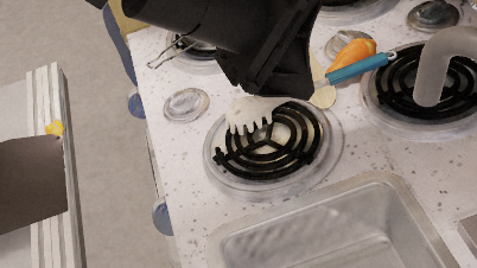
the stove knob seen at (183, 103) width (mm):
35
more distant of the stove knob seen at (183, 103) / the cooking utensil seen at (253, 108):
stove knob
